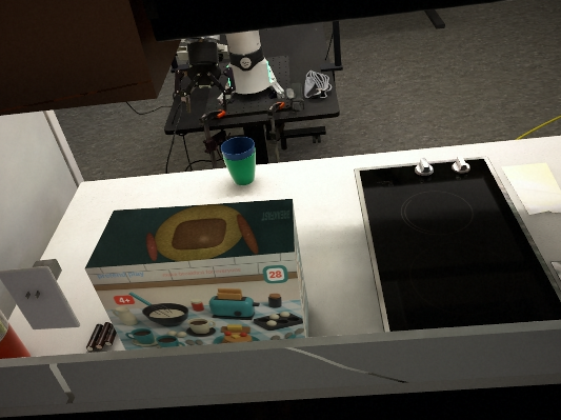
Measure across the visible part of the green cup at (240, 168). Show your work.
Real span ≈ 6.2 cm
Edges: (229, 172), (255, 165)
Span in pixels = √((255 - 229)² + (172 - 165)²) = 27 px
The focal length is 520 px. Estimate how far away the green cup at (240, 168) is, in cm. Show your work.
Depth = focal length × real span / span in pixels = 520 × 6.2 / 27 = 119.4 cm
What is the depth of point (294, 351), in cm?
73.5
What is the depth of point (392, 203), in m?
1.103
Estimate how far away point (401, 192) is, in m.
1.130
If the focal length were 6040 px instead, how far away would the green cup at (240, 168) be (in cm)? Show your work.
Depth = focal length × real span / span in pixels = 6040 × 6.2 / 27 = 1387.0 cm
